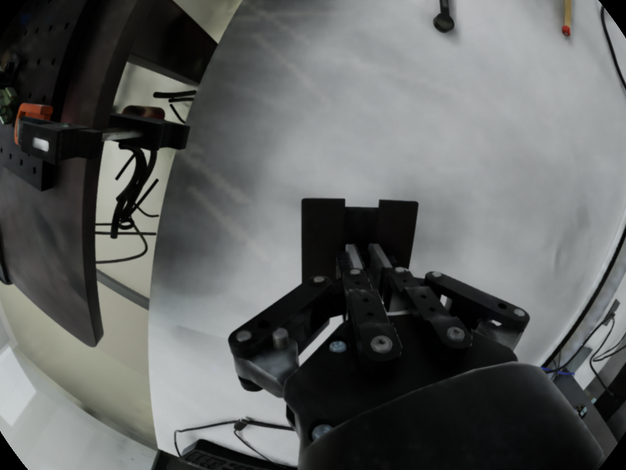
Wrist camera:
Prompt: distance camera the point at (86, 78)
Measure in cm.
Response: 9.1 centimeters

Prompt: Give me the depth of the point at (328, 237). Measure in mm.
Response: 166 millimeters

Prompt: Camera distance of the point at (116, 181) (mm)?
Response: 912 millimeters

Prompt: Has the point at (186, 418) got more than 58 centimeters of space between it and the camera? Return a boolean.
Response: false

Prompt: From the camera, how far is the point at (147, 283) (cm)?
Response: 109.5 centimeters

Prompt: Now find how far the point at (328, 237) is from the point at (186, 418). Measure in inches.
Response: 18.1 inches

